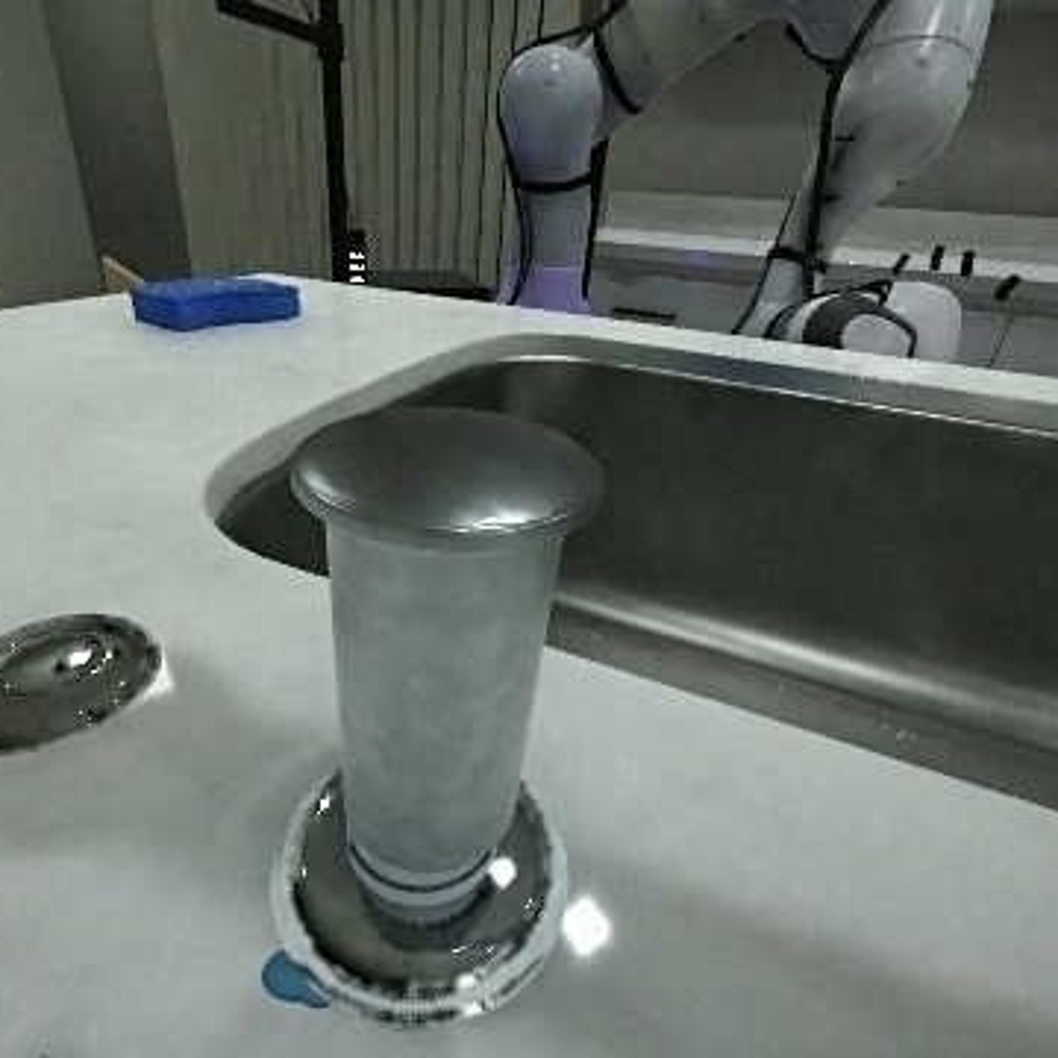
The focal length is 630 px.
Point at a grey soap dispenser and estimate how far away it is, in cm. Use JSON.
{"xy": [409, 568], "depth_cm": 6.7}
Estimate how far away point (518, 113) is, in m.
0.74
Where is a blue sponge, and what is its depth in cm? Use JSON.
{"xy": [210, 301], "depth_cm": 47.3}
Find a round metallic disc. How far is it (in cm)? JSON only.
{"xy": [33, 668], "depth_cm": 14.4}
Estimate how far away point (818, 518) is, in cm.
51.0
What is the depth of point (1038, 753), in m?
0.46
